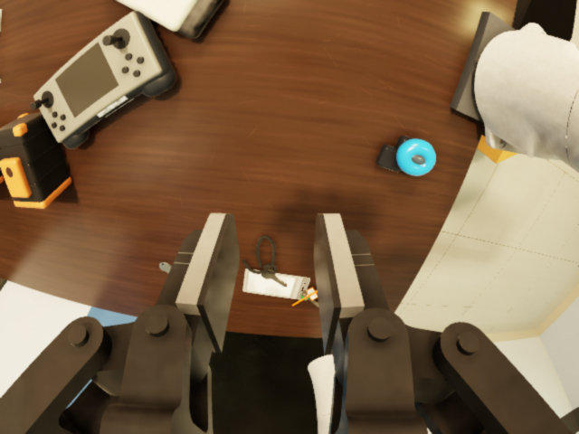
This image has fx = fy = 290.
Q: how far in front of the tool tip is the blue ring near (419,156), along the approach
A: About 24.0 cm
Q: how far in front of the tool tip is the point at (145,111), along the approach
A: About 27.0 cm
Q: how far in front of the tool tip is the point at (142,58), along the approach
A: About 22.8 cm
